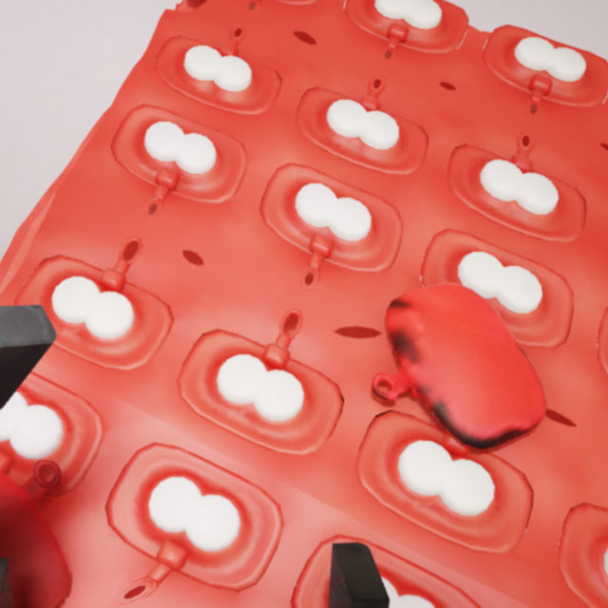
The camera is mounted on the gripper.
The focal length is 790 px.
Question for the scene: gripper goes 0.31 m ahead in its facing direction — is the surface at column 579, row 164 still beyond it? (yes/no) No.
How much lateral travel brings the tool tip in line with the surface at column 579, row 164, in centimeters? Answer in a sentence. I need to move sideways to line up with the surface at column 579, row 164, and the move is 15.3 cm to the right.
